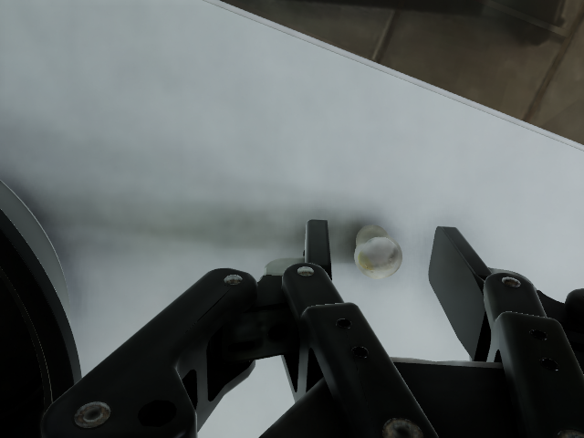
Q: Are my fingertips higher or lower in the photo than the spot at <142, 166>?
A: Lower.
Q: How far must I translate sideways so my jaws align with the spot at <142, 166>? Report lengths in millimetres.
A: 85 left
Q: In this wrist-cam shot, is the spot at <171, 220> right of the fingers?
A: No.
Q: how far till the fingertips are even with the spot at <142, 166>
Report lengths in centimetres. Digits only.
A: 1.0
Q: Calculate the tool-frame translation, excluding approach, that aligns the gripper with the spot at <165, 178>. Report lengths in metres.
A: 0.077 left and 0.022 up
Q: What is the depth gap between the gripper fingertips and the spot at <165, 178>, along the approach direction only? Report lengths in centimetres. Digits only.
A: 1.0
